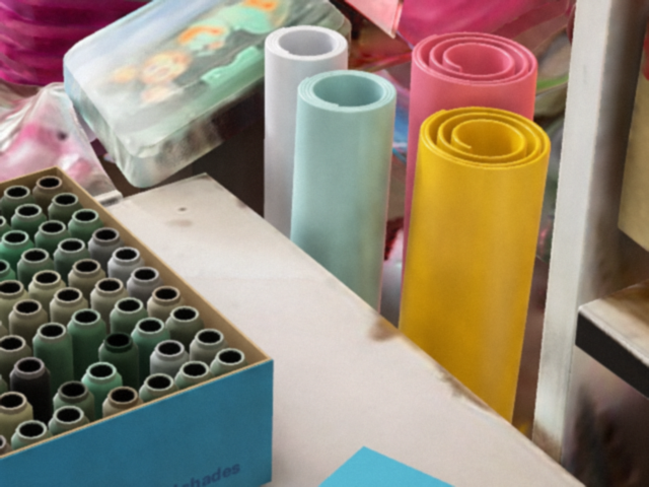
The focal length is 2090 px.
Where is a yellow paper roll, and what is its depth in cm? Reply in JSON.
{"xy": [492, 158], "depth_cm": 99.4}
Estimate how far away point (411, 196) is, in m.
1.093
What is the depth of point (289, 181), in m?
1.099
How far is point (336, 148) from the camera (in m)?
1.026
